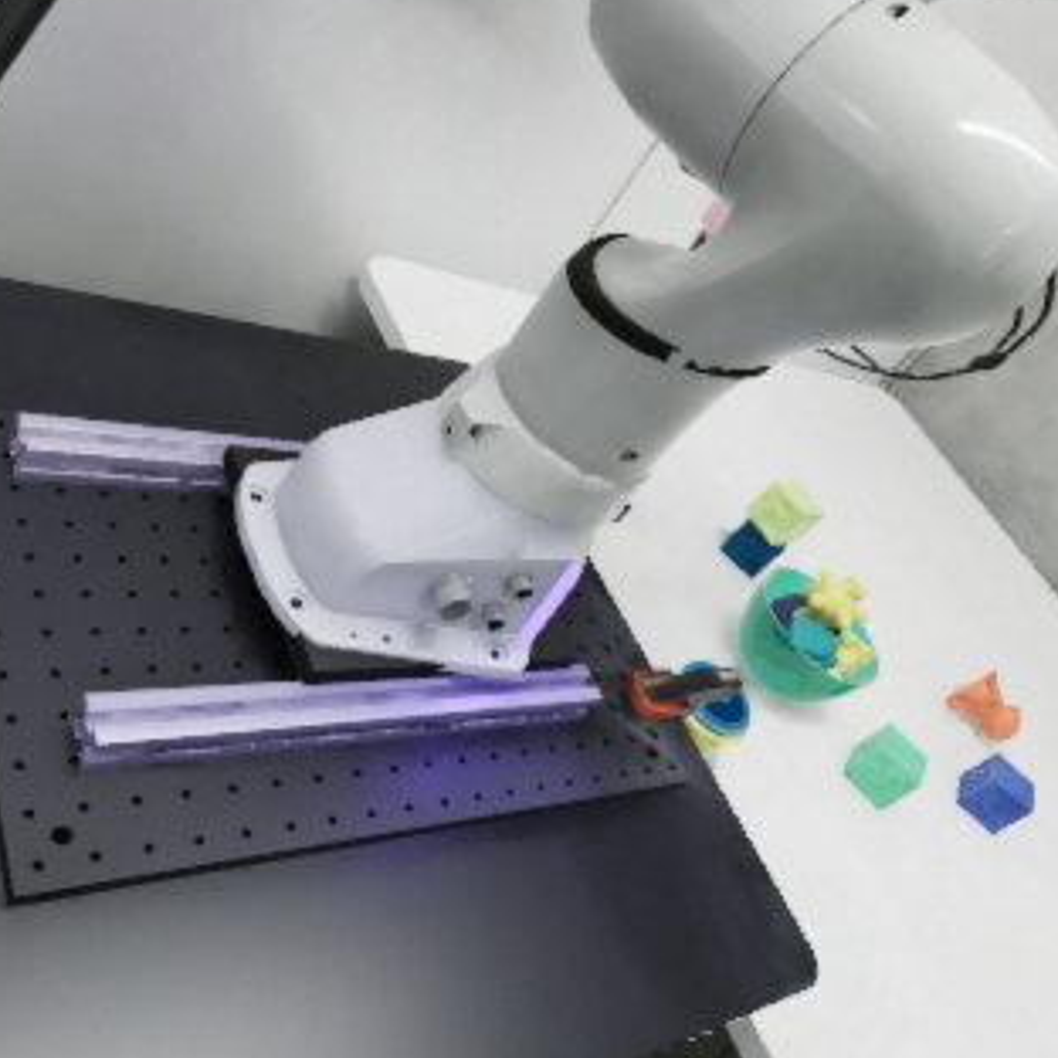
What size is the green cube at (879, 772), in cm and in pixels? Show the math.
Physical size ≈ 7.0 cm
Edges: (861, 791), (910, 743)
Size in pixels = √((910 - 861)² + (791 - 743)²) = 69 px
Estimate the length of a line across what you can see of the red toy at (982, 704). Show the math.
Physical size ≈ 8.5 cm
Edges: (967, 682), (1007, 739)
Size in pixels = √((1007 - 967)² + (739 - 682)²) = 70 px
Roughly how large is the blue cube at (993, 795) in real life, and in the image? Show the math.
Physical size ≈ 7.5 cm
Edges: (973, 817), (1020, 769)
Size in pixels = √((1020 - 973)² + (817 - 769)²) = 67 px
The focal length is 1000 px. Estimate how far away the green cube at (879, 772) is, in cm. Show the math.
Depth = focal length · physical size / size in pixels = 1000 · 7.0 / 69 = 101.4 cm
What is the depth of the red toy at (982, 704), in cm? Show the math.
Depth = focal length · physical size / size in pixels = 1000 · 8.5 / 70 = 121.4 cm
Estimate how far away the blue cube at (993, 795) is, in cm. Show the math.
Depth = focal length · physical size / size in pixels = 1000 · 7.5 / 67 = 111.9 cm
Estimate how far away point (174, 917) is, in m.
0.474
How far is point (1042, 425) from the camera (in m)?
1.730
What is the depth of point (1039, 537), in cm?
173.1
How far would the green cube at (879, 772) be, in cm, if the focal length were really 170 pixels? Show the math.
Depth = focal length · physical size / size in pixels = 170 · 7.0 / 69 = 17.2 cm
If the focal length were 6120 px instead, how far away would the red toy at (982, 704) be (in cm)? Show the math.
Depth = focal length · physical size / size in pixels = 6120 · 8.5 / 70 = 743.1 cm
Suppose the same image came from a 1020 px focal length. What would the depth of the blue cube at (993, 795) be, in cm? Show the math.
Depth = focal length · physical size / size in pixels = 1020 · 7.5 / 67 = 114.2 cm
